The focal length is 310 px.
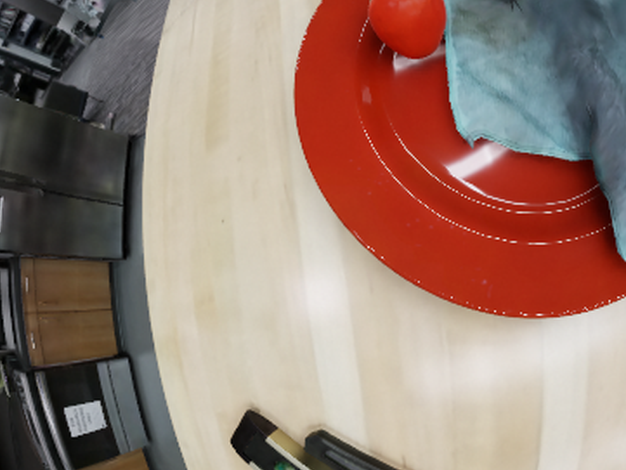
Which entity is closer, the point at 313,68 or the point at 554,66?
the point at 554,66

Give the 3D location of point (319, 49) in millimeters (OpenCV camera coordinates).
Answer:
(2, -111, 166)

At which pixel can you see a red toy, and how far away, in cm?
(411,18), 12.2 cm

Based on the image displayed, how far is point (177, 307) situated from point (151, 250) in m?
0.06

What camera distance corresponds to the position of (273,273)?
0.649 ft

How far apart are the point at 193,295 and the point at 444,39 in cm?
25.1

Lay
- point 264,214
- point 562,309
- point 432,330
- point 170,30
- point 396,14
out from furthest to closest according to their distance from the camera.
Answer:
point 170,30, point 264,214, point 432,330, point 396,14, point 562,309

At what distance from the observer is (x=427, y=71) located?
153mm

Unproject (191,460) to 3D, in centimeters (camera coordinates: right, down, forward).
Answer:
(-12.3, 22.3, 24.0)

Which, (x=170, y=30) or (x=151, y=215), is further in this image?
(x=170, y=30)

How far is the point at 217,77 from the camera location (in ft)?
0.77

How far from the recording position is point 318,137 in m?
0.16

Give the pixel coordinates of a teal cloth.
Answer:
[585, 13]

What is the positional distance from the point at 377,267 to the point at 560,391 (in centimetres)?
12.7

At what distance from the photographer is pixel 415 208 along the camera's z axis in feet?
0.47

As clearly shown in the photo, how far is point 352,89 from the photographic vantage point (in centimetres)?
16.2

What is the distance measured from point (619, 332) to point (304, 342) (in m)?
0.18

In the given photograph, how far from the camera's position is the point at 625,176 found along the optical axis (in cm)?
8.5

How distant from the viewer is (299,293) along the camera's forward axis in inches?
7.42
